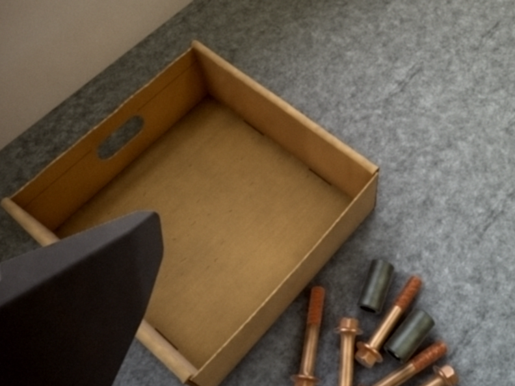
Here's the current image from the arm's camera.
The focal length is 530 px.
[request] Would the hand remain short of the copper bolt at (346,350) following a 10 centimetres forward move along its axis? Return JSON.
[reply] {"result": true}
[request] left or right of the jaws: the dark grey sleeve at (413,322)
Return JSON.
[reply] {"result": "right"}
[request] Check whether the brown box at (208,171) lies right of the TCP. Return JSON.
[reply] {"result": false}
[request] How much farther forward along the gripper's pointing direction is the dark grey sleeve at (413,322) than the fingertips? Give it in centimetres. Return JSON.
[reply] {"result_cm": 19.9}
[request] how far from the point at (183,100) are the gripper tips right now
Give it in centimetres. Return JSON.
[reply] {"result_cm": 36.4}
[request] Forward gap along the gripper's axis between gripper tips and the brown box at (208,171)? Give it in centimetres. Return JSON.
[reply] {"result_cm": 30.3}
